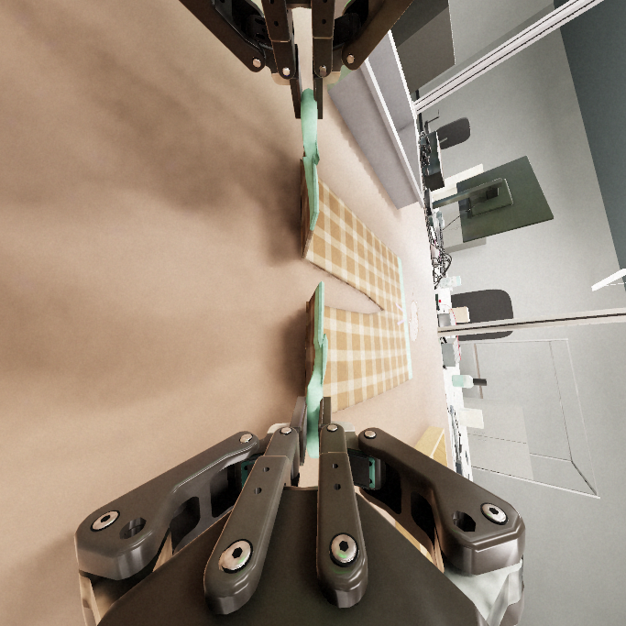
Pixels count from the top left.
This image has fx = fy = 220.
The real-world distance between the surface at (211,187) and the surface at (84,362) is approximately 14.4 centimetres.
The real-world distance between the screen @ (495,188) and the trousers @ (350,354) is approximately 131.6 centimetres.
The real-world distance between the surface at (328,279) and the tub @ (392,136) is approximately 33.4 centimetres.
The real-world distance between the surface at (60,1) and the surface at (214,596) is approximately 26.3 centimetres.
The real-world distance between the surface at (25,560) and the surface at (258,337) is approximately 14.6 centimetres.
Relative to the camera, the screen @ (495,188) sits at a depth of 105.0 centimetres.
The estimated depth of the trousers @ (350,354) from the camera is 31.1 centimetres.
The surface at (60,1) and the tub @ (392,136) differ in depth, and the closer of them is the surface at (60,1).
